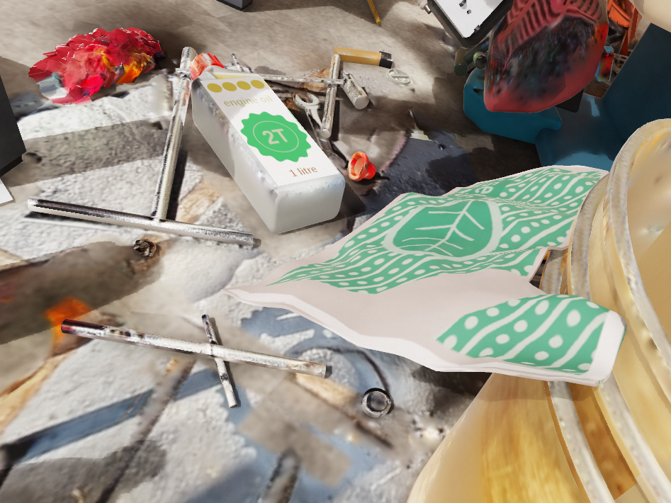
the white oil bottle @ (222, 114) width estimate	0.087 metres
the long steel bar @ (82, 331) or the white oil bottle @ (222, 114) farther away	the white oil bottle
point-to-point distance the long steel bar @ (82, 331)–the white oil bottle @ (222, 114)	0.245 metres
